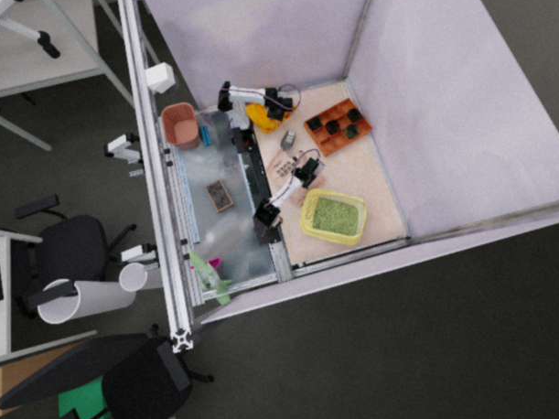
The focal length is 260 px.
Estimate the camera's range to the perforated plastic basket at pixel (x=173, y=127). I need it in m. No need to be exact.
1.7 m
is the camera less than 0.5 m away from the light green plastic bag at pixel (x=209, y=271)
Reply YES or NO.
NO
In this picture, how far from the camera is the flat rectangular block at pixel (x=213, y=189)? I need it in m. No need to be exact.
1.6 m
The brown wooden compartment box at pixel (x=339, y=112) — depth? I need it in m. No need to be exact.
1.8 m
How much distance lies between the spot at (x=403, y=136) and the brown wooden compartment box at pixel (x=339, y=112), point to point? I need it in m. No need to be exact.
0.5 m
What is the distance between the camera and the spot at (x=343, y=64)? I need it in m. No need to be exact.
1.8 m
I want to know how far the perforated plastic basket at pixel (x=173, y=127) is from the spot at (x=405, y=127). I need it in m. No need to be exact.
1.4 m
